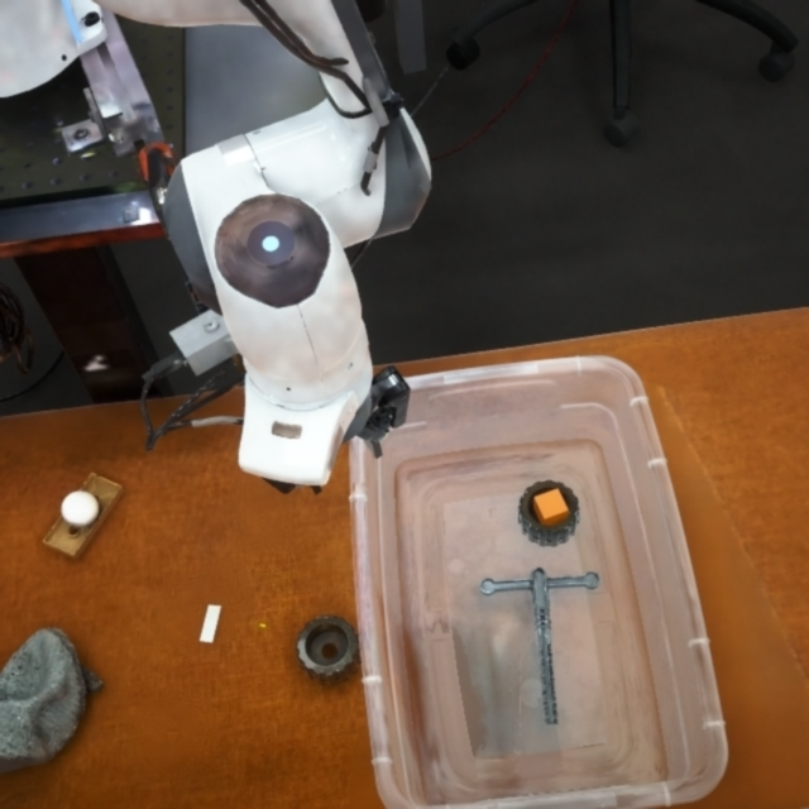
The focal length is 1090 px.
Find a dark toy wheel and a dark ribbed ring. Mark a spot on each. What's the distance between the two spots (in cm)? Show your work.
Dark toy wheel: at (529, 529), depth ≈ 105.1 cm
Dark ribbed ring: at (317, 628), depth ≈ 102.3 cm
Gap in the image plane ≈ 22.1 cm
Depth gap = 105.1 − 102.3 = 2.8 cm
Straight-line distance = √(gap in the image plane² + depth gap²) = √(22.1² + 2.8²) = 22.3 cm
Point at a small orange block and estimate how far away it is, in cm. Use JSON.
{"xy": [553, 513], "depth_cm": 104.5}
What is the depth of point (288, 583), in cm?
107.7
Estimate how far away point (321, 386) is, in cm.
73.3
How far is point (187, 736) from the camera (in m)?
1.010
